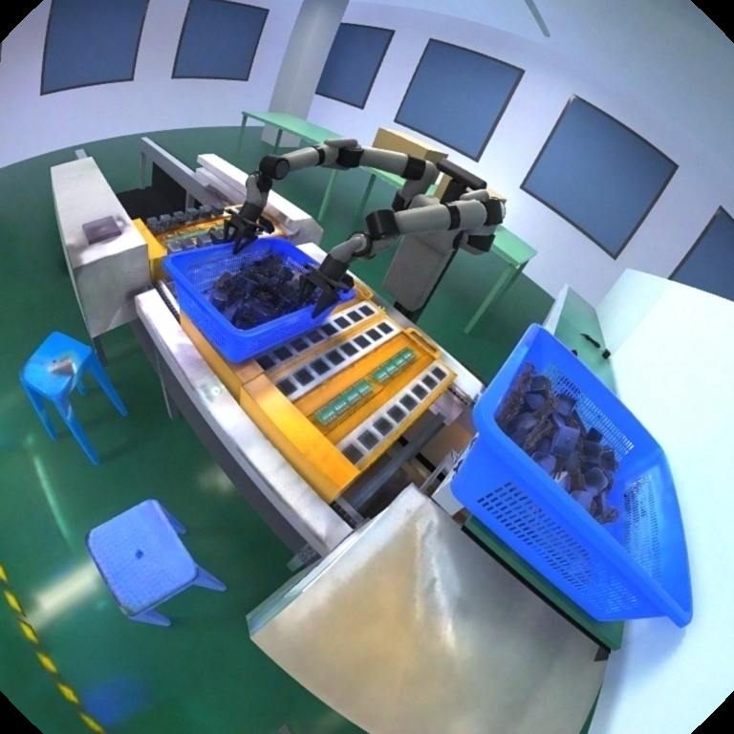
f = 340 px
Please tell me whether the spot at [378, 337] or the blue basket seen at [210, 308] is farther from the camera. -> It's the spot at [378, 337].
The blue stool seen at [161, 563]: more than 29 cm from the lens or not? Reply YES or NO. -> YES.
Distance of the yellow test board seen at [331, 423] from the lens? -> It's 75.7 cm away.
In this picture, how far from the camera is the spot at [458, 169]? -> Estimated at 90.0 cm.
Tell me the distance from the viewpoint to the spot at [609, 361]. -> Approximately 134.3 cm.
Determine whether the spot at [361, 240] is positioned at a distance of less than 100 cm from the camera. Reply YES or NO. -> YES.
